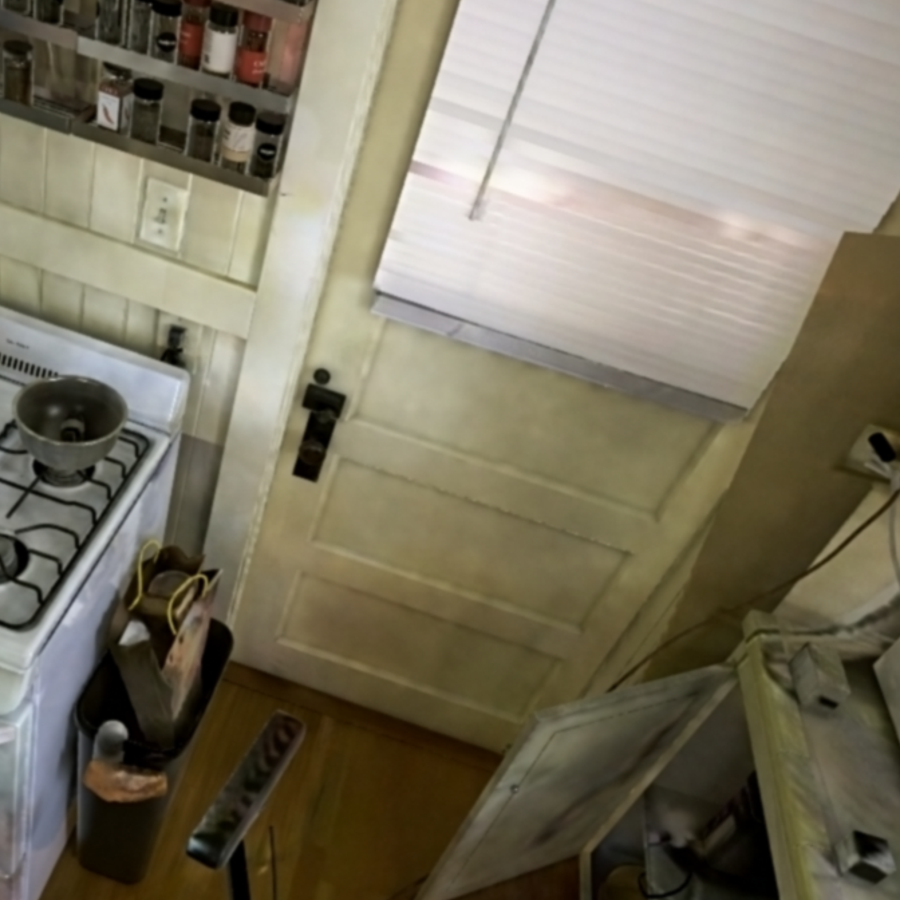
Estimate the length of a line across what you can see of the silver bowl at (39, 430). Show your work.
Physical size ≈ 16.1 cm
Edge pixels: (17, 422), (125, 422)
Size in the image = 125 − 17 = 108 px
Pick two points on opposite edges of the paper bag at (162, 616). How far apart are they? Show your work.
Physical size ≈ 35.6 cm
Edge pixels: (145, 737), (173, 545)
Size in the image = √((173 − 145)² + (737 − 545)²) = 194 px
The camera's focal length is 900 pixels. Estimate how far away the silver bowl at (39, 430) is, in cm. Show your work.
Depth = focal length × physical size / size in the image = 900 × 16.1 / 108 = 134.2 cm
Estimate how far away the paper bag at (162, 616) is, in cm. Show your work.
Depth = focal length × physical size / size in the image = 900 × 35.6 / 194 = 165.2 cm
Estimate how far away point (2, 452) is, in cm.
150.5
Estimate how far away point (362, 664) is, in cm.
226.6
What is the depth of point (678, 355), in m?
1.537
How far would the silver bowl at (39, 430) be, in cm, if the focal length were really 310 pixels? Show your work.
Depth = focal length × physical size / size in the image = 310 × 16.1 / 108 = 46.2 cm
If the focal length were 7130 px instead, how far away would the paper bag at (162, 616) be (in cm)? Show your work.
Depth = focal length × physical size / size in the image = 7130 × 35.6 / 194 = 1308.4 cm
